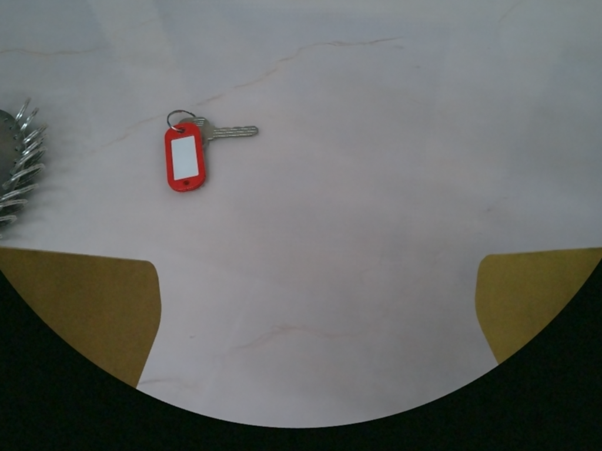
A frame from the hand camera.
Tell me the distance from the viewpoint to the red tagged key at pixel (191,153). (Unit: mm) ~247 millimetres
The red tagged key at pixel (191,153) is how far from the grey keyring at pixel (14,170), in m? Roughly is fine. ~0.10 metres
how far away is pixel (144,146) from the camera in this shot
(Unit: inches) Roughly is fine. ~10 inches
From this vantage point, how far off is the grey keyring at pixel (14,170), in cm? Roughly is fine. ~23 centimetres
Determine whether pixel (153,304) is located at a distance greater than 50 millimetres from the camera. yes
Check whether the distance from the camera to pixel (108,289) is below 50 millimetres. no
